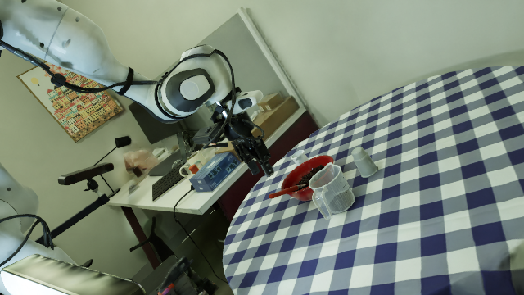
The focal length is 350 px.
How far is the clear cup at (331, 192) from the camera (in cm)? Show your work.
True size ~ 11.1 cm
Opposite edges: (319, 171), (343, 212)
Size in pixels = sqrt((343 - 319)**2 + (212 - 171)**2) = 48 px
Depth = focal length * true size / size in pixels = 350 * 11.1 / 48 = 80.9 cm
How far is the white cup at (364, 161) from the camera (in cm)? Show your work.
True size ~ 7.6 cm
Opposite edges: (358, 147), (371, 175)
Size in pixels = sqrt((371 - 358)**2 + (175 - 147)**2) = 31 px
Depth = focal length * true size / size in pixels = 350 * 7.6 / 31 = 85.8 cm
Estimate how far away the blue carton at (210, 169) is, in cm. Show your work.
True size ~ 21.1 cm
Opposite edges: (194, 185), (228, 152)
Size in pixels = sqrt((228 - 194)**2 + (185 - 152)**2) = 47 px
Depth = focal length * true size / size in pixels = 350 * 21.1 / 47 = 157.1 cm
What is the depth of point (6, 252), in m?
0.586
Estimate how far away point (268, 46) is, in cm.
170.6
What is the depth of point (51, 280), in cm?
29.9
